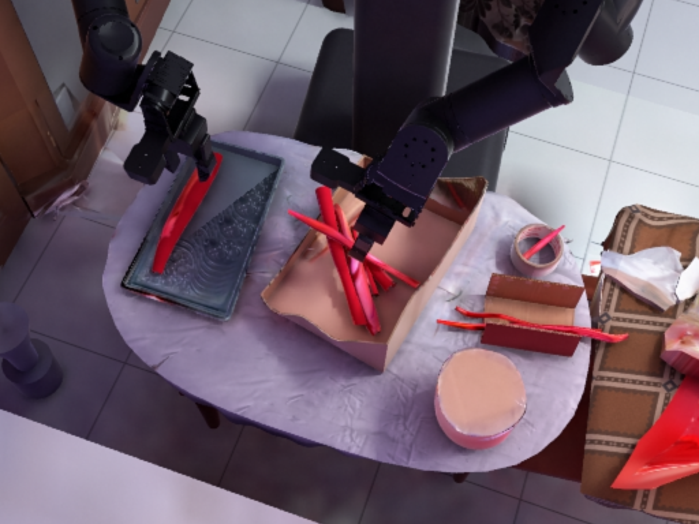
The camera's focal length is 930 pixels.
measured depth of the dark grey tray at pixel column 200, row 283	1.59 m
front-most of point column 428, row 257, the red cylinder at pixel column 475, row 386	The red cylinder at pixel column 475, row 386
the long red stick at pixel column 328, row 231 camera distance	1.57 m
